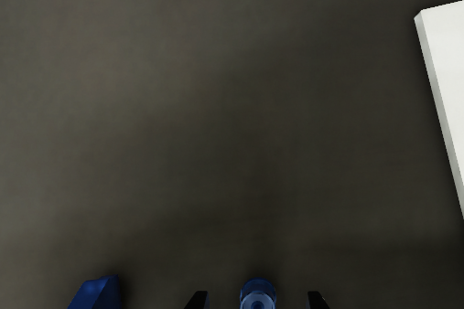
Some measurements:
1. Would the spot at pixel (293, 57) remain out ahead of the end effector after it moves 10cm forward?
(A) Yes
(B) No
B
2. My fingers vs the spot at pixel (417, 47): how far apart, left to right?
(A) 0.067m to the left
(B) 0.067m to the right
B
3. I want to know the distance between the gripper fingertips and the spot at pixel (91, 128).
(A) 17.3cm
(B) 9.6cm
B
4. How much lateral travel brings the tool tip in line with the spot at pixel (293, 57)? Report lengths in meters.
0.014m to the right
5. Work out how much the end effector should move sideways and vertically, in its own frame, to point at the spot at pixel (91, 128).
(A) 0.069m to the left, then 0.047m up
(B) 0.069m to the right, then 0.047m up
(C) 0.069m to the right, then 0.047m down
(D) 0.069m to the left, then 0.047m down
A
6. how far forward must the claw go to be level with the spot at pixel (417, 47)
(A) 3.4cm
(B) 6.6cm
B
